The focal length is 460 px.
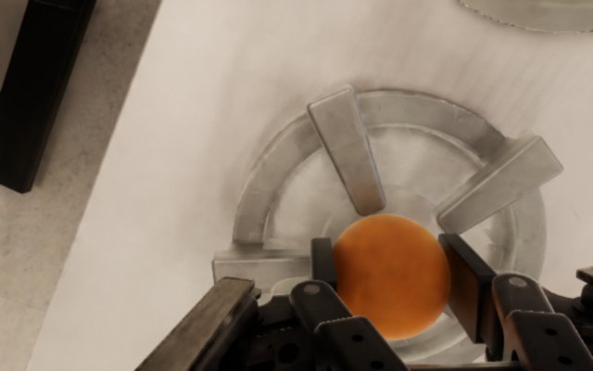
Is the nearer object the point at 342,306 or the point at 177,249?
the point at 342,306

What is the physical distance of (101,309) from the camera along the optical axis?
21.1 centimetres

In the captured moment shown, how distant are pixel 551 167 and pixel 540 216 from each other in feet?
0.094

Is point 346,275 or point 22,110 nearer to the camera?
point 346,275

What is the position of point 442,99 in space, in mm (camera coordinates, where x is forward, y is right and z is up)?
(185, 59, 35)

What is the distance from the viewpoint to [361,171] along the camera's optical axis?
0.167m

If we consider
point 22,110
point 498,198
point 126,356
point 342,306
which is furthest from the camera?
point 22,110

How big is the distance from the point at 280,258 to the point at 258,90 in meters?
0.068

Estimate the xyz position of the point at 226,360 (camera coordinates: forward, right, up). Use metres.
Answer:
(0.117, -0.018, -0.045)

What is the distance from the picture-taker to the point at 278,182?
18.3cm

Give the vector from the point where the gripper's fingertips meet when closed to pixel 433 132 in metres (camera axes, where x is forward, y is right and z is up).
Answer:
(0.008, 0.021, 0.048)

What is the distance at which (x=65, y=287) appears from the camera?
209mm

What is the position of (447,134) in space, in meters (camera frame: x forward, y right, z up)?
(0.177, 0.059, 0.020)

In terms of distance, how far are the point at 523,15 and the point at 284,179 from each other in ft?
0.362

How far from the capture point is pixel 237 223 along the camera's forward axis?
0.187 meters

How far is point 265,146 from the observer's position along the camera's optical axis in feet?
0.626

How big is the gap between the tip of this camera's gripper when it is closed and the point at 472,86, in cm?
7.9

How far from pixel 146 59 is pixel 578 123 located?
0.177m

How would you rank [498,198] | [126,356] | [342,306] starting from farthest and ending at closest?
1. [126,356]
2. [498,198]
3. [342,306]

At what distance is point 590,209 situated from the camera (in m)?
0.196

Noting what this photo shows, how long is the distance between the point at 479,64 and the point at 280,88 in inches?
3.14

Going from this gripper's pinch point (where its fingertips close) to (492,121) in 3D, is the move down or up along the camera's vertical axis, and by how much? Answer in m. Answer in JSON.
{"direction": "up", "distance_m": 0.053}

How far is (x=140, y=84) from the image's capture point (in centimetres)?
18.5

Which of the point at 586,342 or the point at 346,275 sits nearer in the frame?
the point at 586,342

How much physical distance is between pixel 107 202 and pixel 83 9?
0.470m

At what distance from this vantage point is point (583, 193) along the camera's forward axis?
19.4 cm

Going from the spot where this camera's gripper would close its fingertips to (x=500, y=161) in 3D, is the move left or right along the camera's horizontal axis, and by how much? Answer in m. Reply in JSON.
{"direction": "right", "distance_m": 0.043}
